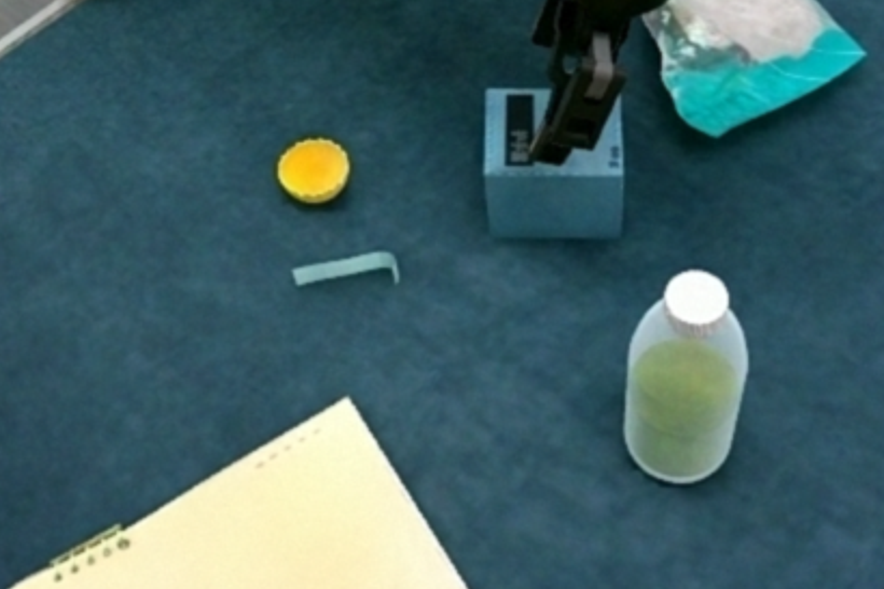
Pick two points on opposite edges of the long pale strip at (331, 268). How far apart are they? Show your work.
True span ≈ 6.4 cm
Edges: (297, 269), (396, 267)
Span in pixels = √((396 − 297)² + (269 − 267)²) = 99 px
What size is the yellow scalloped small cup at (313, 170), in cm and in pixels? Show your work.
True span ≈ 4.5 cm
Edges: (284, 185), (344, 155)
Span in pixels = √((344 − 284)² + (185 − 155)²) = 67 px
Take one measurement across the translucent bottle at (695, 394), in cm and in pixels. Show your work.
True span ≈ 5.8 cm
Edges: (627, 383), (739, 402)
Span in pixels = √((739 − 627)² + (402 − 383)²) = 114 px
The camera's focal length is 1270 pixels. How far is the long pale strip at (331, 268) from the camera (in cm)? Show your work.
Depth = focal length × true span / span in pixels = 1270 × 6.4 / 99 = 82.1 cm
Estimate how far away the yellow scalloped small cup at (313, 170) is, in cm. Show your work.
Depth = focal length × true span / span in pixels = 1270 × 4.5 / 67 = 85.3 cm
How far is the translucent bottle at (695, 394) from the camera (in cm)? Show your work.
Depth = focal length × true span / span in pixels = 1270 × 5.8 / 114 = 64.6 cm
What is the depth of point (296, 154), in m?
0.86
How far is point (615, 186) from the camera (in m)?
0.77
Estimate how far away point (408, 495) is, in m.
0.73
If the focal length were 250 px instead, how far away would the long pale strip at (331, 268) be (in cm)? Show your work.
Depth = focal length × true span / span in pixels = 250 × 6.4 / 99 = 16.2 cm
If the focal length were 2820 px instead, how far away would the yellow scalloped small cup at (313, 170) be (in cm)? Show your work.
Depth = focal length × true span / span in pixels = 2820 × 4.5 / 67 = 189.4 cm
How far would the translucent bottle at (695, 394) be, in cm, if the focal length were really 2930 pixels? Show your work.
Depth = focal length × true span / span in pixels = 2930 × 5.8 / 114 = 149.1 cm
